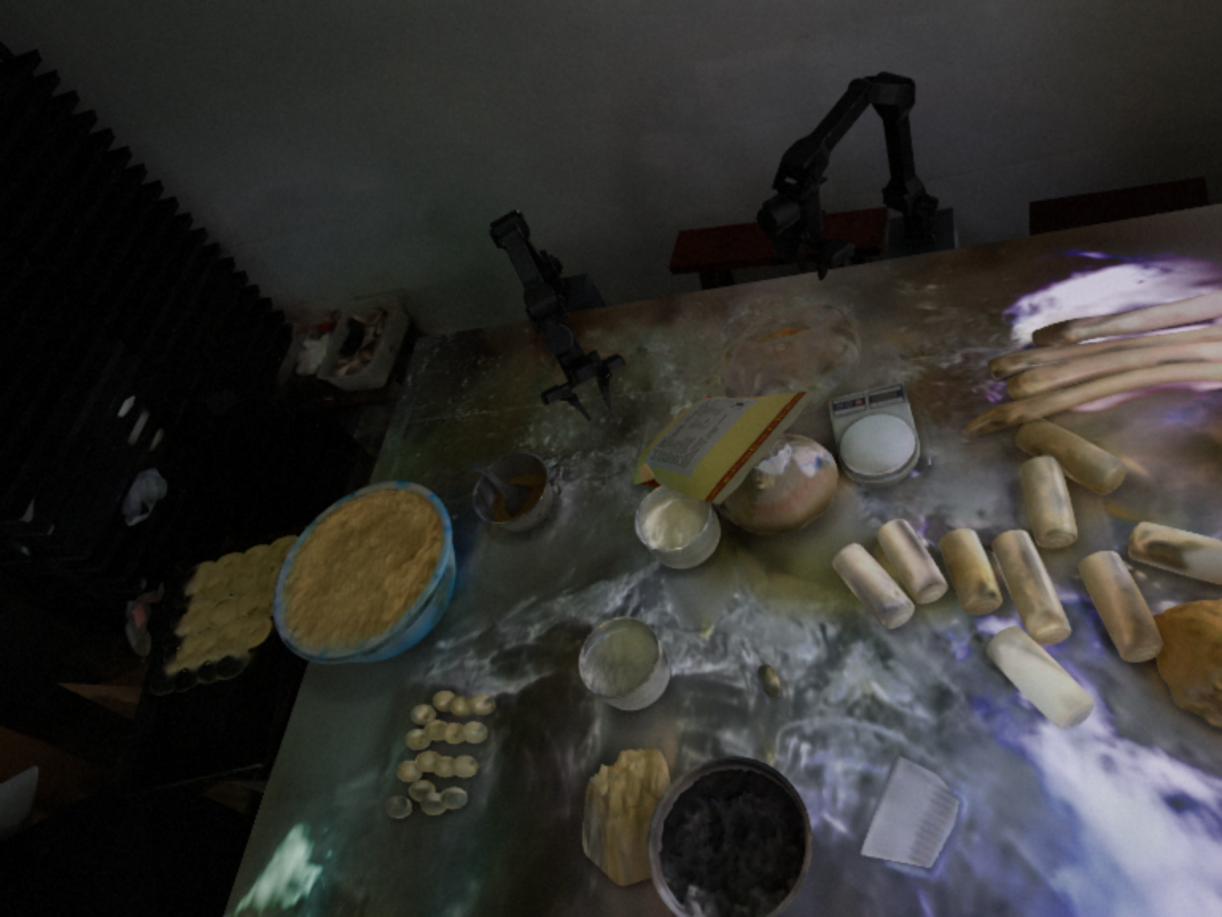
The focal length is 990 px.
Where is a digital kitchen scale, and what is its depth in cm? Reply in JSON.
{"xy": [866, 451], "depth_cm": 190.3}
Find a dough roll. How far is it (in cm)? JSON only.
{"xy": [1050, 686], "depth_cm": 150.8}
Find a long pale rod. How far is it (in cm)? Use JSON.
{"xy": [1073, 333], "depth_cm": 187.5}
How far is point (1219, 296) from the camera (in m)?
1.793
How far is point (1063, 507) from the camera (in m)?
1.667
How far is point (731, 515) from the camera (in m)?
1.907
